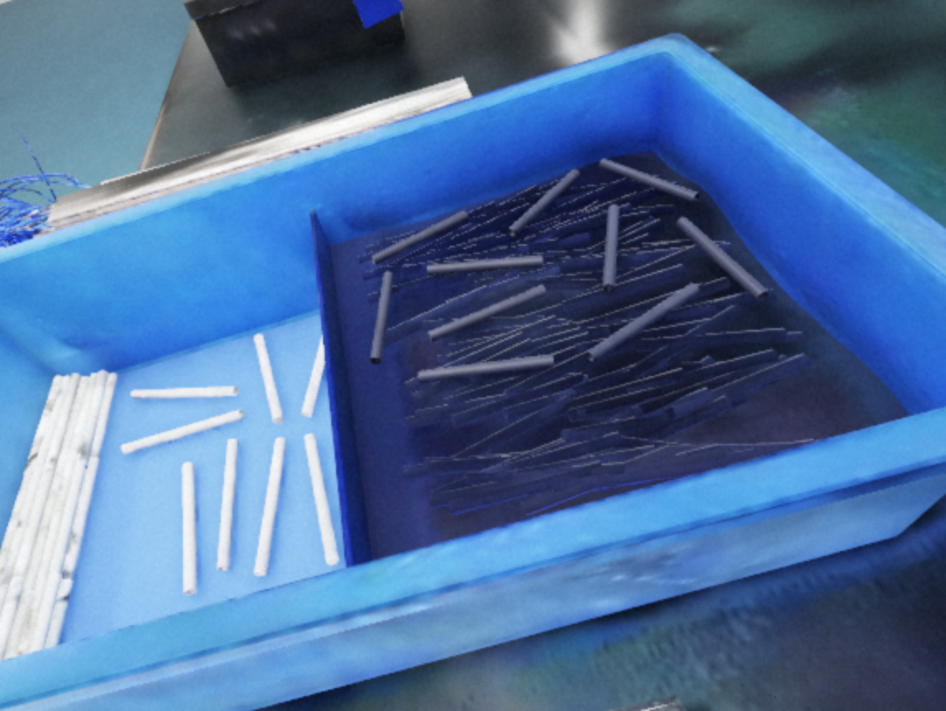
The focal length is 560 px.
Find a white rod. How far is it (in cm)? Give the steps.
Location: (190, 431)
Edge pixels: (122, 450), (243, 413)
Apparent size = sqrt((243 - 122)**2 + (450 - 413)**2) = 127 px
Actual size ~ 6.4 cm
Distance from the camera = focal length * actual size / apparent size = 560 * 6.4 / 127 = 28.2 cm
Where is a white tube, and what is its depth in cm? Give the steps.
Location: (188, 527)
Edge pixels: (190, 461), (190, 595)
Apparent size = 595 - 461 = 134 px
Actual size ~ 6.2 cm
Distance from the camera = focal length * actual size / apparent size = 560 * 6.2 / 134 = 25.9 cm
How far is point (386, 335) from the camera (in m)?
0.22
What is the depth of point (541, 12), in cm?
51.2
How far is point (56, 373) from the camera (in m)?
0.31
